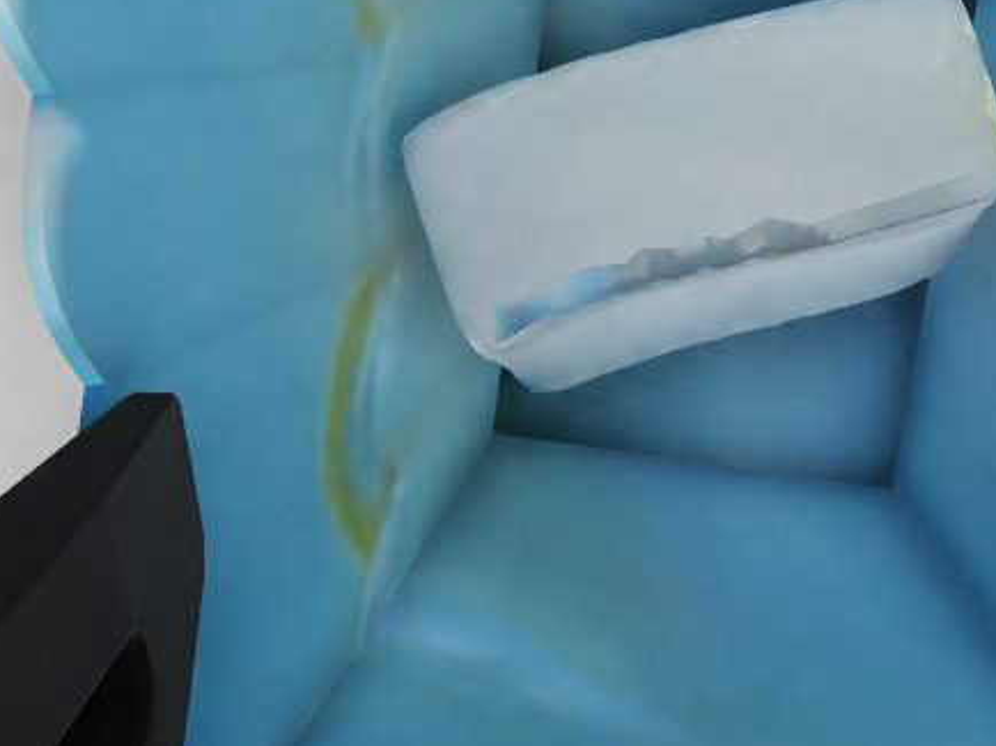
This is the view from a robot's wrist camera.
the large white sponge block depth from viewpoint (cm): 16.0
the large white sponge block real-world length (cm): 4.6
